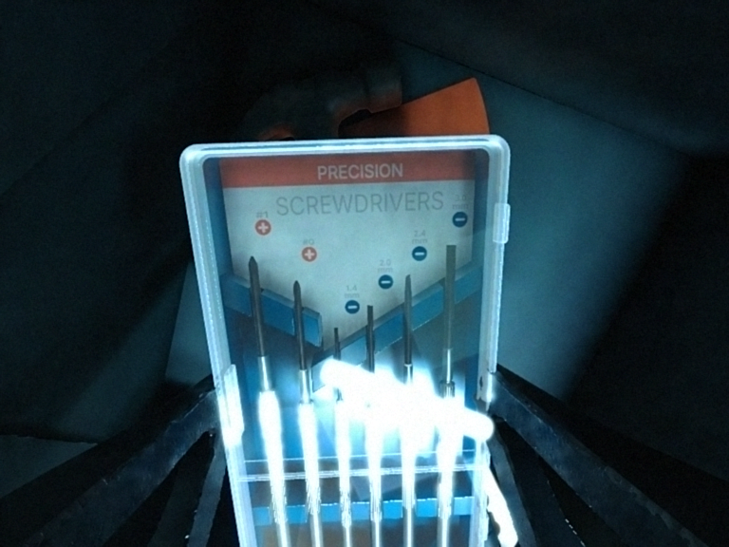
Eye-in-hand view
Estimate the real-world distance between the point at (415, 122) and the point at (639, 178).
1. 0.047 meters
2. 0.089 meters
2
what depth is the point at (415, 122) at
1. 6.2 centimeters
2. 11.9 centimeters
2
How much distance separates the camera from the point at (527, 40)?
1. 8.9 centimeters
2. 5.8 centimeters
1
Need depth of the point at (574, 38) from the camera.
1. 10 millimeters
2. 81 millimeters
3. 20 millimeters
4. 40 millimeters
2
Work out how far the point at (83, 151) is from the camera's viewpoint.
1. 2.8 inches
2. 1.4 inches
1
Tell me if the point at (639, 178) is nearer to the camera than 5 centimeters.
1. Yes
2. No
2
